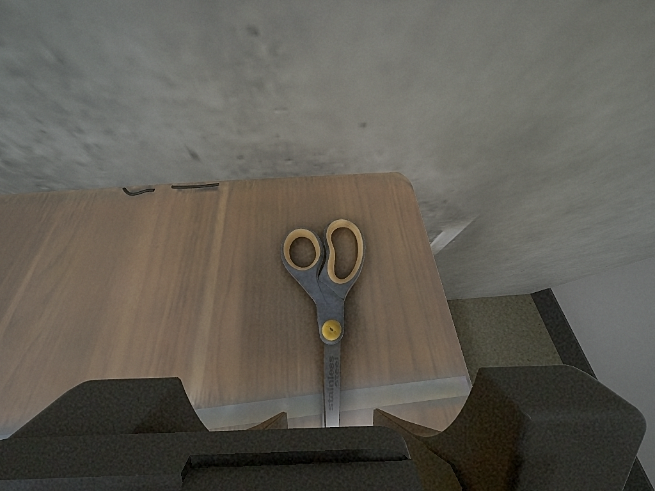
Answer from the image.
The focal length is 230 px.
Before grasping the spot at (395,375), does the gripper need to go left? -> no
lateral offset of the spot at (387,288) from the gripper fingers, in metres? No need to be exact. -> 0.06 right
How far the fingers are from the scissors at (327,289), in metres? No need to be exact. Just the number. -> 0.09
How far ahead along the tool axis is the spot at (387,288) from the TCP, in metres? No need to be exact. Just the number. -> 0.10
As seen by the hand camera, should the hand move up or down to line up on the spot at (148,69)? -> up
Would you say the spot at (148,69) is left or right of the gripper? -> left
Find the distance between the spot at (148,69) and the camera. Use metres. No need to be exact. Just the number. -> 0.17
